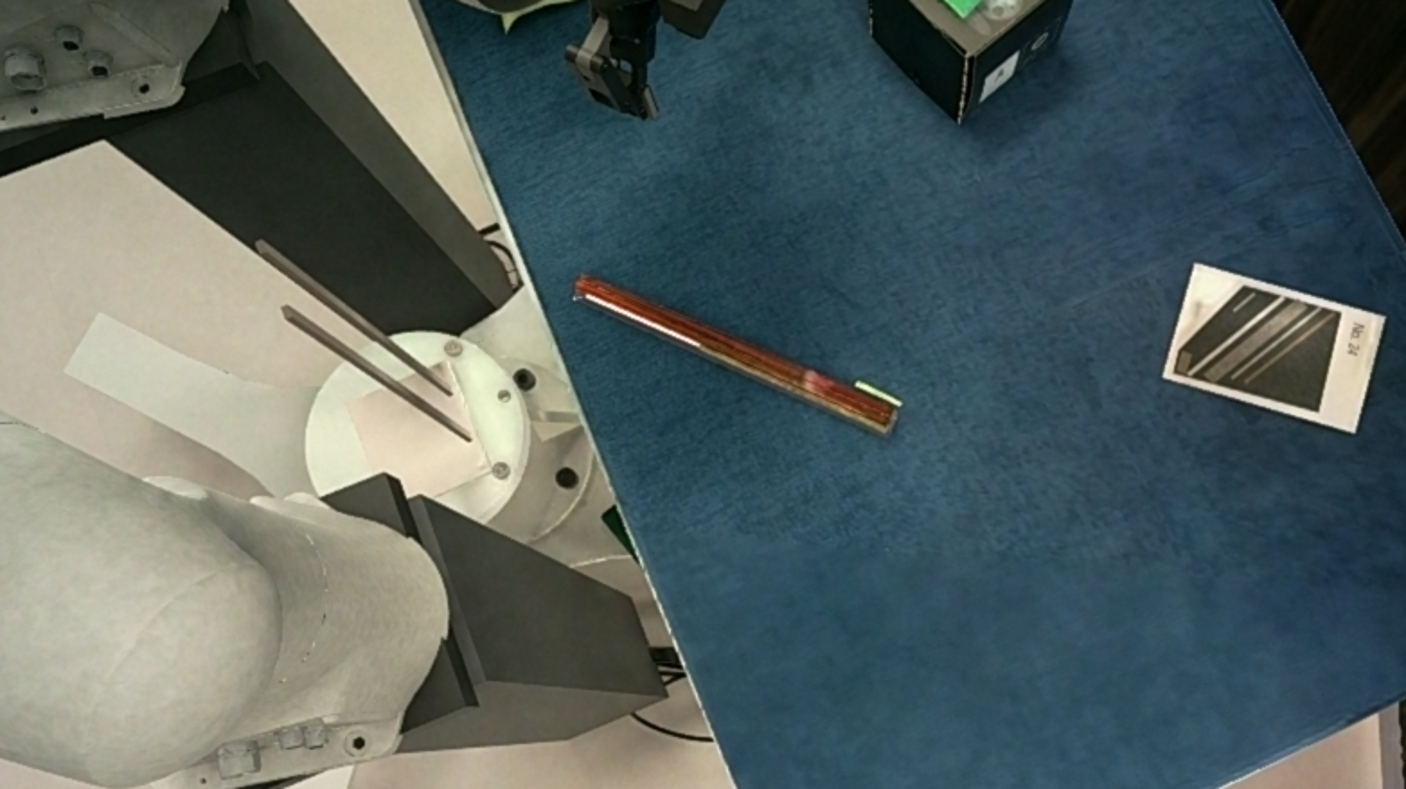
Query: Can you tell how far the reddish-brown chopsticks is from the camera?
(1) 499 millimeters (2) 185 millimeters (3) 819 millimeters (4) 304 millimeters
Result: 3
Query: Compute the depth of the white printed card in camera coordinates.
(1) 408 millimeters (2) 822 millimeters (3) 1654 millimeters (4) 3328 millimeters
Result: 2
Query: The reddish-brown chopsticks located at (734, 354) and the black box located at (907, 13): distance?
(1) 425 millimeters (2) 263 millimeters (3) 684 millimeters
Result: 2
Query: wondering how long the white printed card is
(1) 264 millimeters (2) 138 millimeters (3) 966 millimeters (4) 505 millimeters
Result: 2
